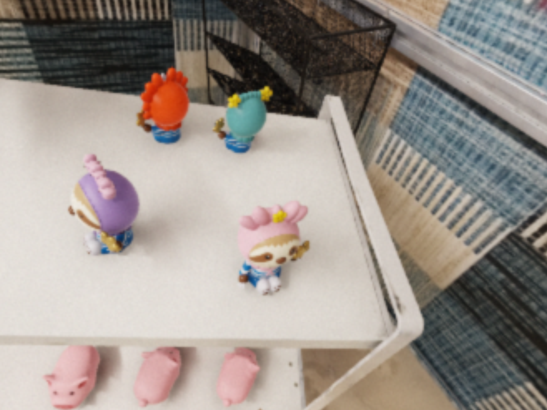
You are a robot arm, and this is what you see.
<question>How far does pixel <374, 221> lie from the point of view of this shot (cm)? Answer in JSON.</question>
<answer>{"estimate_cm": 17.4}</answer>
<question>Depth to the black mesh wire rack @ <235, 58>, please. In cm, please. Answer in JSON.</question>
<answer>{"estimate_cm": 55.6}</answer>
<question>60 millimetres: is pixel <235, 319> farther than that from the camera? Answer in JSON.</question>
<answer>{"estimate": true}</answer>
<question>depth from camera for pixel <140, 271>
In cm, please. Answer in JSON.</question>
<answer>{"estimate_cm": 15.5}</answer>
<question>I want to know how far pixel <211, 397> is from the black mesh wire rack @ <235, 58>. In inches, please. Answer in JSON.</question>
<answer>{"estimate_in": 19.9}</answer>
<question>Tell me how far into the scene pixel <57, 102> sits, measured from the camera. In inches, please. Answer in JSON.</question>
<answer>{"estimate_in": 9.4}</answer>
